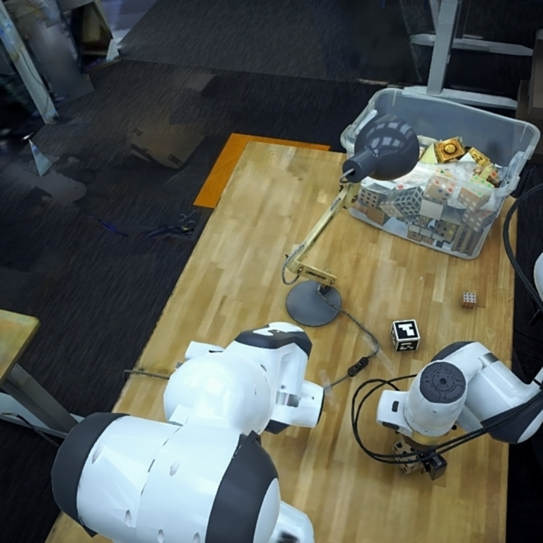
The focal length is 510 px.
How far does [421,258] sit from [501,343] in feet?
1.039

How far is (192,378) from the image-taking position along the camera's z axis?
52.0 cm

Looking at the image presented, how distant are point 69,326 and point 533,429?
199.3 centimetres

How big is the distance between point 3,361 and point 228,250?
660mm

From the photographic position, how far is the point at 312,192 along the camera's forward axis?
1637 mm

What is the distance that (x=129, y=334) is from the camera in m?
2.238

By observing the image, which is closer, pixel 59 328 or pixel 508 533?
pixel 508 533

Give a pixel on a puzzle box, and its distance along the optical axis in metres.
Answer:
[445, 147], 1.412 metres

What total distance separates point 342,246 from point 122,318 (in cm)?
122.3

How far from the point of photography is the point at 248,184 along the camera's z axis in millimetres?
1685

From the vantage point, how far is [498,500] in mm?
1047

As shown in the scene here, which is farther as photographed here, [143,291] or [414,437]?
[143,291]

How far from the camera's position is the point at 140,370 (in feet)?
4.269

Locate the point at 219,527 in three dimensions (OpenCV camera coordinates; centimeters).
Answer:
(-4.3, 20.9, 41.5)

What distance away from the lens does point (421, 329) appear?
4.273 ft

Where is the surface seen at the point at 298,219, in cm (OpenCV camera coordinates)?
(8.4, -16.1, 157.1)

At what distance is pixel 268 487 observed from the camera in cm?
44.3

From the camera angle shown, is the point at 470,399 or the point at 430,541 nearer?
the point at 470,399
